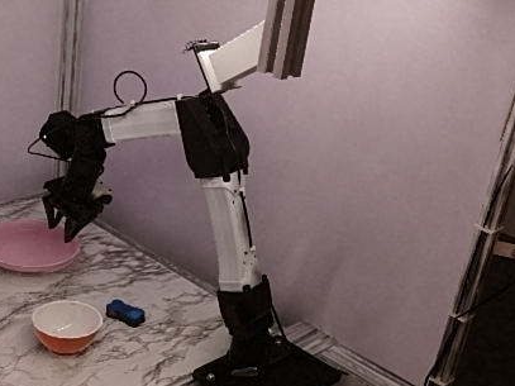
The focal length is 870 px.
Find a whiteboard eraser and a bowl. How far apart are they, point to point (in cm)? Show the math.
Whiteboard eraser: at (125, 310), depth ≈ 159.5 cm
Bowl: at (81, 324), depth ≈ 152.6 cm
Gap in the image plane ≈ 7.2 cm
Depth gap = 159.5 - 152.6 = 6.9 cm
Total distance = √(gap in the image plane² + depth gap²) = √(7.2² + 6.9²) = 10.0 cm
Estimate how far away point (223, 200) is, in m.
1.392
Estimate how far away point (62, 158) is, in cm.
158.3
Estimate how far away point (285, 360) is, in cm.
154.0
